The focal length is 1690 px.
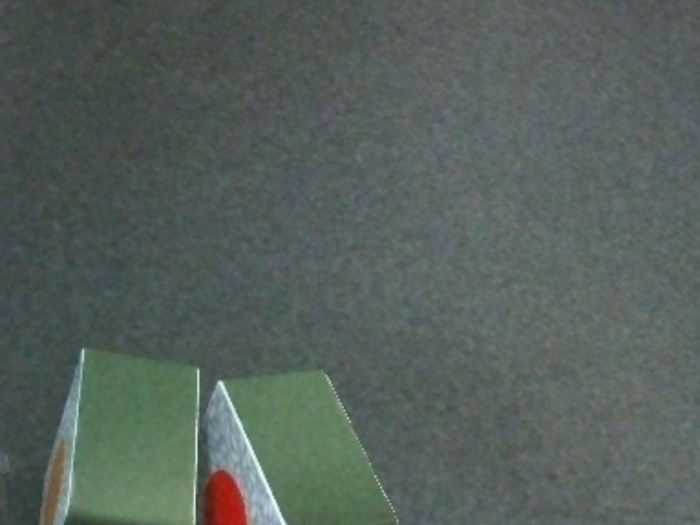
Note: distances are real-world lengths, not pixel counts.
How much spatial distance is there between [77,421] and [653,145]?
9.19 inches

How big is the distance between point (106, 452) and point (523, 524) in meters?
0.105

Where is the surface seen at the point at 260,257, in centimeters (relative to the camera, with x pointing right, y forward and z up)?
(-2.0, 38.6, 0.1)

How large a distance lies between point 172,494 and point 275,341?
0.298 feet

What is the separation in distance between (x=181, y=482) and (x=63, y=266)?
0.095 metres

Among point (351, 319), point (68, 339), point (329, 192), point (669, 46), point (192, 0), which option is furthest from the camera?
point (669, 46)

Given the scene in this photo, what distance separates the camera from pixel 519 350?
1.278 ft

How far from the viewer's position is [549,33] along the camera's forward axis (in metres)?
0.496

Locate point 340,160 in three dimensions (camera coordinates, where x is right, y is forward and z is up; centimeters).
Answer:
(-0.2, 42.1, 2.5)

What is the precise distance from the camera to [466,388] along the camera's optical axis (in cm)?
37.5

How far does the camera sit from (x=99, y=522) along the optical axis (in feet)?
0.898

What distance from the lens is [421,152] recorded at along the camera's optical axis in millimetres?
433

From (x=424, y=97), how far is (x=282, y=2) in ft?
0.160

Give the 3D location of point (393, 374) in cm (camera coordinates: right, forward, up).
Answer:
(1.0, 37.1, -2.4)

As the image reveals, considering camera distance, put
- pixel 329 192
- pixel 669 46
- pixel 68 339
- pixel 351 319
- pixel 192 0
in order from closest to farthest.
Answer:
pixel 68 339 < pixel 351 319 < pixel 329 192 < pixel 192 0 < pixel 669 46

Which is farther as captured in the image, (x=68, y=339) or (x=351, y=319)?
(x=351, y=319)

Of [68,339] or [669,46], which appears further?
[669,46]

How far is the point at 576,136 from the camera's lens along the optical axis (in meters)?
0.461

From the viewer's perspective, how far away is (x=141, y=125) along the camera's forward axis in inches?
16.02

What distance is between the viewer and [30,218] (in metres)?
0.372

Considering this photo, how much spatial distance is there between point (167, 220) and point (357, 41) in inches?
4.00

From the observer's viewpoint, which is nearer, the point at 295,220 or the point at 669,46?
the point at 295,220

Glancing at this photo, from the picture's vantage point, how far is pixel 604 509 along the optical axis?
1.182 ft
